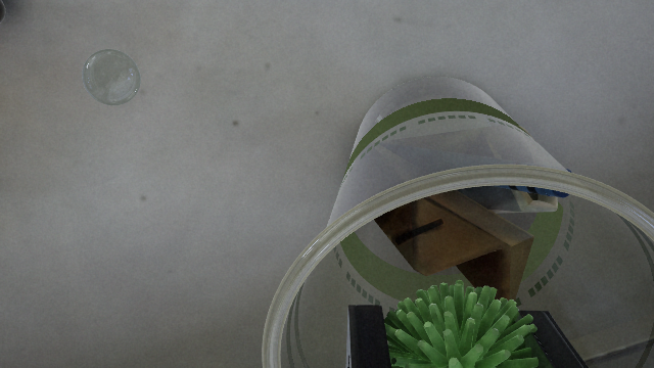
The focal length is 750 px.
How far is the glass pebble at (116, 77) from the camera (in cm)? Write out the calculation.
Actual size: about 1.9 cm
Edges: (81, 77), (140, 77)
Apparent size = 140 - 81 = 59 px
Depth = focal length * actual size / apparent size = 750 * 1.9 / 59 = 24.2 cm
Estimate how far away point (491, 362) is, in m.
0.15
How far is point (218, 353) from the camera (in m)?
0.31
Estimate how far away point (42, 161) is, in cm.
26.8
